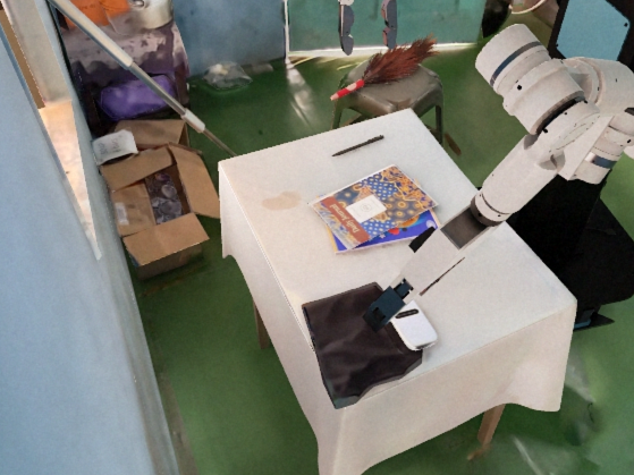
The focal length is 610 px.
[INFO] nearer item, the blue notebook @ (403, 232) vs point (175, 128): the blue notebook @ (403, 232)
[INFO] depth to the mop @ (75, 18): 1.6 meters
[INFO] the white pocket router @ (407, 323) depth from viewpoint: 1.1 meters
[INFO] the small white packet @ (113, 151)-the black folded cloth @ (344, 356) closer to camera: the black folded cloth
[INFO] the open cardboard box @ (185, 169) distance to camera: 2.1 meters
